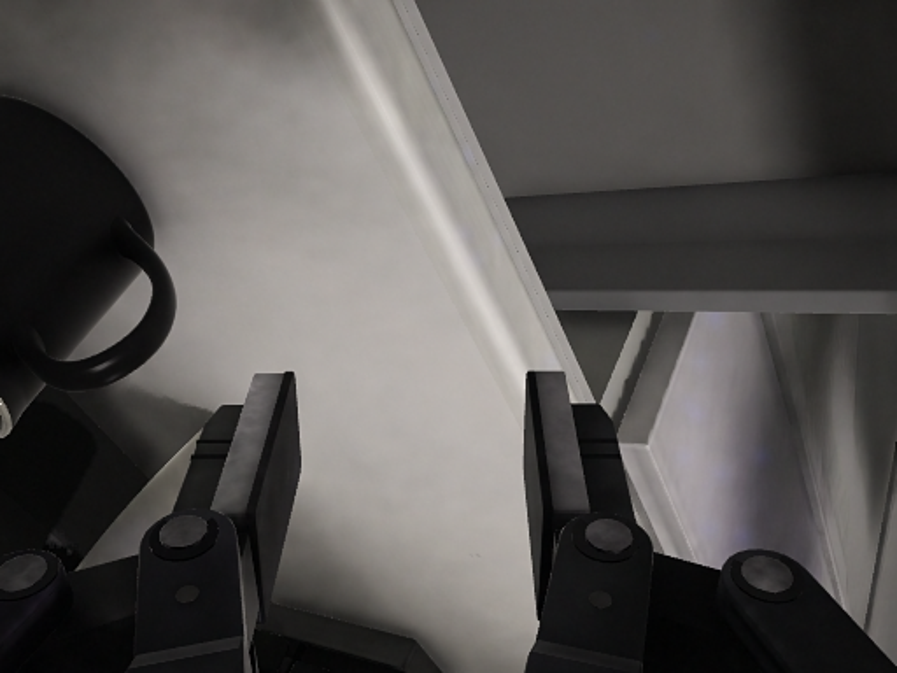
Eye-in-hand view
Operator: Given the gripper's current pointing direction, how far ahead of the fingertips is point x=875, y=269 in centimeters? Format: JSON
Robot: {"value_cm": 23.6}
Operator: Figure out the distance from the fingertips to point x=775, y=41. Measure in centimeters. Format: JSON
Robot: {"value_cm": 32.0}
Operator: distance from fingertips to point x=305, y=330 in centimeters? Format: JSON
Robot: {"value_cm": 21.1}
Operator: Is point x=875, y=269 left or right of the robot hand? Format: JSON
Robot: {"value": "right"}
